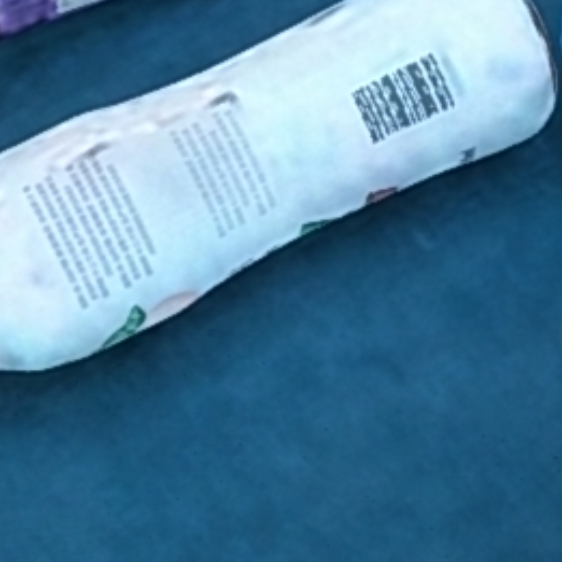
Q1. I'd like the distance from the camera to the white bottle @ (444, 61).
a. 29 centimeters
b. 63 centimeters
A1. b

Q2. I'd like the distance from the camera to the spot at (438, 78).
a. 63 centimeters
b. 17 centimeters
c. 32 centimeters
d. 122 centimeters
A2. a

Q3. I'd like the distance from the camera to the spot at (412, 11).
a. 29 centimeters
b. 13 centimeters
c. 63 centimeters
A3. c

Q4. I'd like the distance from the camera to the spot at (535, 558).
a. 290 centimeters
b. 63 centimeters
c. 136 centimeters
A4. b

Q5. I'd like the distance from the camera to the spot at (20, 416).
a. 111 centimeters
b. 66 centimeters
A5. b

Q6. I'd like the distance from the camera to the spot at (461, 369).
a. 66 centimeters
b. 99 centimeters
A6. a

